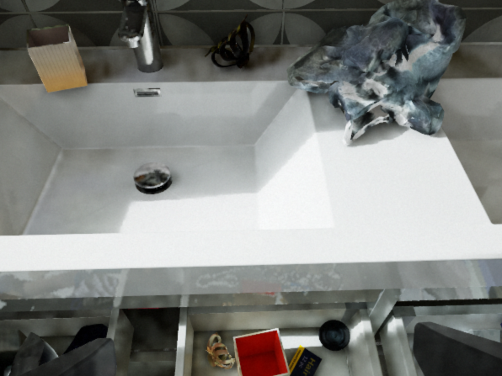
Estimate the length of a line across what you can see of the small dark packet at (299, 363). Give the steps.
Actual size ≈ 4.1 cm
Edges: (292, 359), (314, 371)
Size in pixels = sqrt((314 - 292)^2 + (371 - 359)^2) = 25 px
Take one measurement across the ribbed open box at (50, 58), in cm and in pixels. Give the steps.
Actual size ≈ 7.6 cm
Edges: (32, 62), (79, 53)
Size in pixels = sqrt((79 - 32)^2 + (62 - 53)^2) = 48 px
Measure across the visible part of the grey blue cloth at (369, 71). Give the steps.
Actual size ≈ 24.5 cm
Edges: (288, 81), (448, 62)
Size in pixels = sqrt((448 - 288)^2 + (81 - 62)^2) = 161 px
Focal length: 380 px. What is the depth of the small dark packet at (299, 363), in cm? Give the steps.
Distance = focal length * actual size / size in pixels = 380 * 4.1 / 25 = 62.3 cm
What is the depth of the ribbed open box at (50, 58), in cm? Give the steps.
Distance = focal length * actual size / size in pixels = 380 * 7.6 / 48 = 60.2 cm
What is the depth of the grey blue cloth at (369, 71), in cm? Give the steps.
Distance = focal length * actual size / size in pixels = 380 * 24.5 / 161 = 57.8 cm
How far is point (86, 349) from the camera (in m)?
0.096
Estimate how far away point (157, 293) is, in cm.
48.7
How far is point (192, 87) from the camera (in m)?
0.667
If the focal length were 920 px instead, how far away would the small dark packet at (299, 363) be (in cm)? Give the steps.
Distance = focal length * actual size / size in pixels = 920 * 4.1 / 25 = 150.9 cm
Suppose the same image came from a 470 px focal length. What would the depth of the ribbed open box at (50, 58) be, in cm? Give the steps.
Distance = focal length * actual size / size in pixels = 470 * 7.6 / 48 = 74.4 cm
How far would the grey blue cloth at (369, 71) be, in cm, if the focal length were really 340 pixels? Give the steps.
Distance = focal length * actual size / size in pixels = 340 * 24.5 / 161 = 51.7 cm
